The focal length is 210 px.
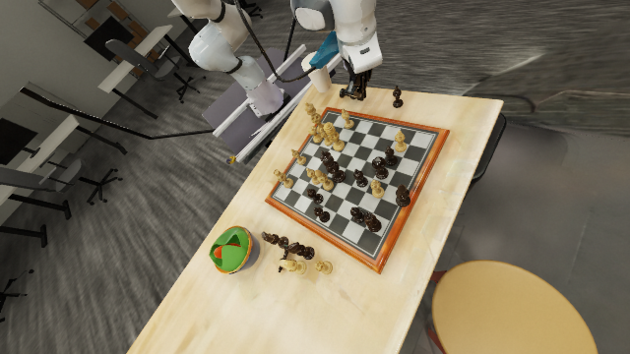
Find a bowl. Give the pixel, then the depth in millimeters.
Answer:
(237, 255), 517 millimeters

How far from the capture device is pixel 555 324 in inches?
20.42

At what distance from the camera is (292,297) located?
0.492 metres

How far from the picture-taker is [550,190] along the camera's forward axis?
116.9cm

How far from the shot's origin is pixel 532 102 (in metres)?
1.413

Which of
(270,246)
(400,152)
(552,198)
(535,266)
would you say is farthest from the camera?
(552,198)

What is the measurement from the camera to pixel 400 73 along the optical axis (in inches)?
78.56

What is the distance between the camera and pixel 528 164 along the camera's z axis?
4.149 ft

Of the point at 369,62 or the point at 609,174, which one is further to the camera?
the point at 609,174

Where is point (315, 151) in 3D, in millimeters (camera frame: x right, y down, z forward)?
(1, -76, 638)

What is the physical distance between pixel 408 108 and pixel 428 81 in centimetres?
155.9

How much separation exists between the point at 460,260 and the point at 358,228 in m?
1.070

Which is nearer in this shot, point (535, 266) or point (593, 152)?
point (535, 266)

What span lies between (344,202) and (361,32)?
1.230 feet

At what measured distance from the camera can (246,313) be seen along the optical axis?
1.703ft

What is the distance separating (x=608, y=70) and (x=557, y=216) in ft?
3.500

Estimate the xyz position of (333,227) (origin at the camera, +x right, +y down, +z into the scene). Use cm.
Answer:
(4.4, 12.2, 50.6)

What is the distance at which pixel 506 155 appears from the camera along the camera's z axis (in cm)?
133.1
